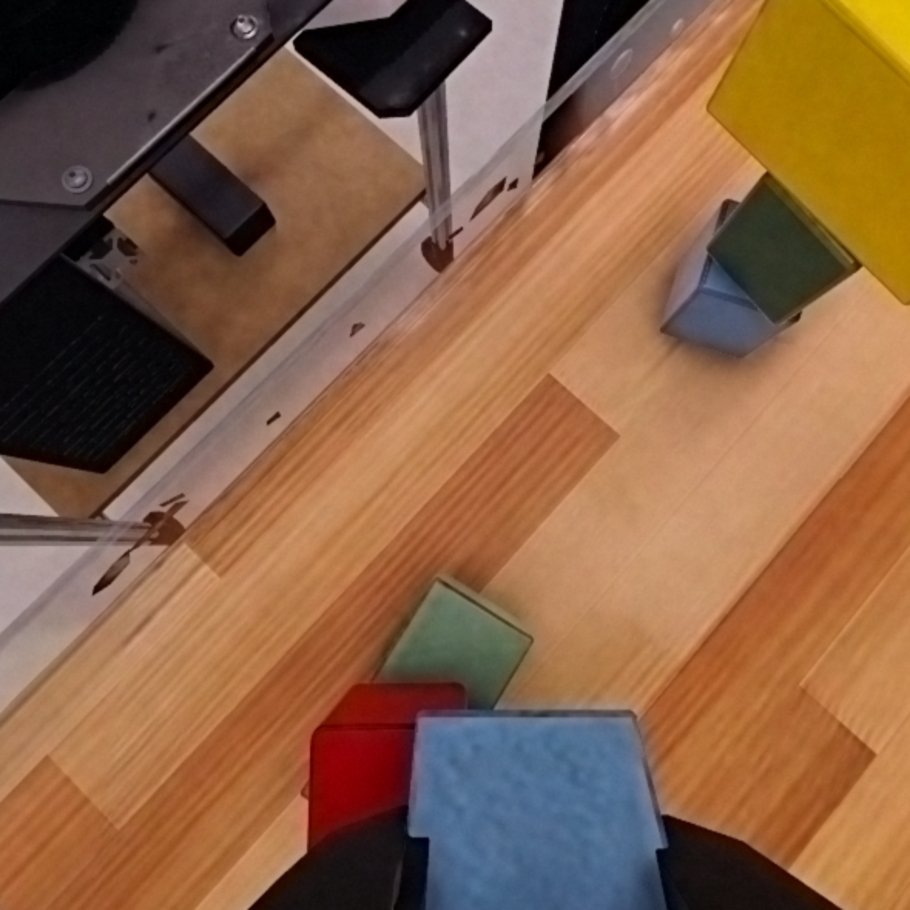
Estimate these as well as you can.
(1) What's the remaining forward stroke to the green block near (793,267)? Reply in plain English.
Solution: I'd say 4.4 cm.
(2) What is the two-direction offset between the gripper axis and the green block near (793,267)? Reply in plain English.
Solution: Shift it 6.7 cm to the right and 10.7 cm up.
